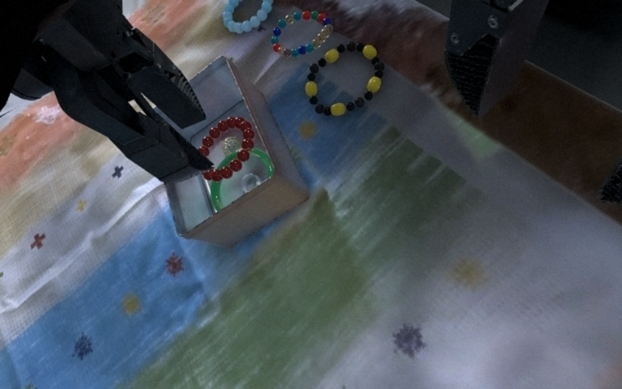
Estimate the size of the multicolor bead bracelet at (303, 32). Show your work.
True size ≈ 7.1 cm
Edges: (271, 42), (331, 24)
Size in pixels = √((331 - 271)² + (42 - 24)²) = 63 px
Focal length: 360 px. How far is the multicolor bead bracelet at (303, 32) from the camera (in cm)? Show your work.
Distance = focal length · true size / size in pixels = 360 · 7.1 / 63 = 40.6 cm
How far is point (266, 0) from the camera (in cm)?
42.8
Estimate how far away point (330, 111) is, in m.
0.348
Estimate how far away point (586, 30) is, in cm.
60.4
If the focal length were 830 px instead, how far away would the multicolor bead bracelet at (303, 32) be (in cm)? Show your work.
Distance = focal length · true size / size in pixels = 830 · 7.1 / 63 = 93.5 cm
